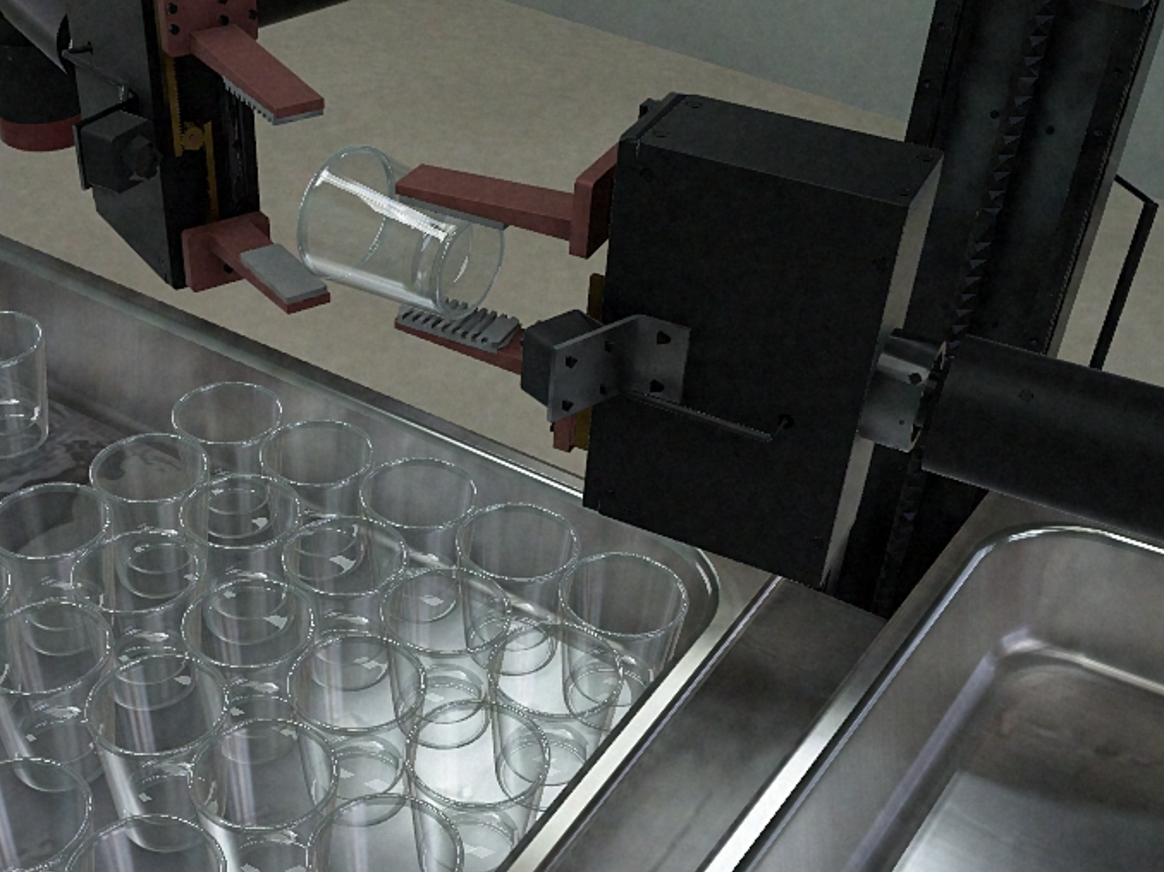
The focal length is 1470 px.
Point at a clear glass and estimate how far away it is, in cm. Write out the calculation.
Pixel: (375, 236)
Endpoints: (302, 199), (501, 261)
Apparent size = √((501 - 302)² + (261 - 199)²) = 208 px
Real size ≈ 7.3 cm
Distance from the camera = focal length × real size / apparent size = 1470 × 7.3 / 208 = 51.6 cm
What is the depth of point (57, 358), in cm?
79.2
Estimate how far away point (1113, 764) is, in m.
0.60
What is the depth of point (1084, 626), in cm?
64.5
